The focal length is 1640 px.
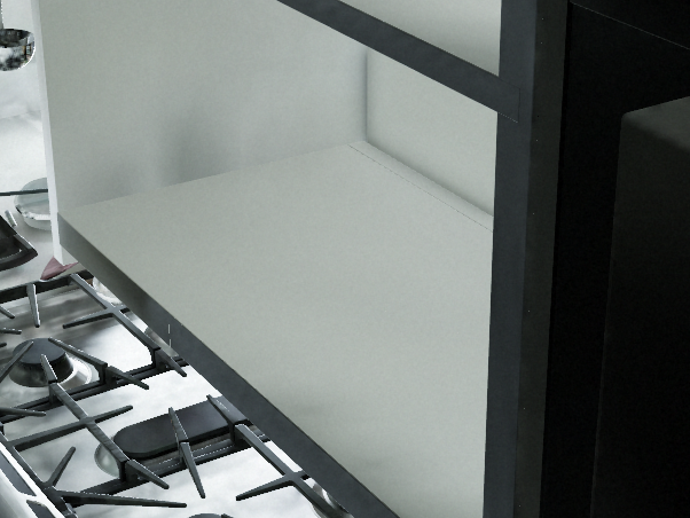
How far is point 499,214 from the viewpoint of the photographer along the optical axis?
0.80 meters

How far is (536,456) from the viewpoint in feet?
2.77

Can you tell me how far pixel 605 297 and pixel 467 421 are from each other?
256 mm

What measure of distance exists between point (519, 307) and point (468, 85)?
11.1 cm

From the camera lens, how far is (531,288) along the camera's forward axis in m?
0.80

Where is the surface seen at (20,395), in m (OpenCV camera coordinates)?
(-0.434, 0.183, 2.189)

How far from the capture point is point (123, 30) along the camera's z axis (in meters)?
1.32

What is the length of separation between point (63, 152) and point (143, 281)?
0.16 m

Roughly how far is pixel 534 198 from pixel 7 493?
1171mm

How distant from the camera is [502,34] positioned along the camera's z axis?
2.481ft

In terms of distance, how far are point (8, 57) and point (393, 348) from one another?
3.708ft

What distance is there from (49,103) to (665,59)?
654mm

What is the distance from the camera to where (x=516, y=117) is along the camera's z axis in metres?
0.76

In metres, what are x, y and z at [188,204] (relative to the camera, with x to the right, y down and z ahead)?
(-0.130, -0.045, 1.361)

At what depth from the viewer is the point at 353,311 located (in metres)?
1.19

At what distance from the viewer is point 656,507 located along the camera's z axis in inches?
31.56

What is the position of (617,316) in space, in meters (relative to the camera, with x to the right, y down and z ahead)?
(0.131, 0.028, 0.790)

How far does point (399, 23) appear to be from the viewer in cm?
84.0
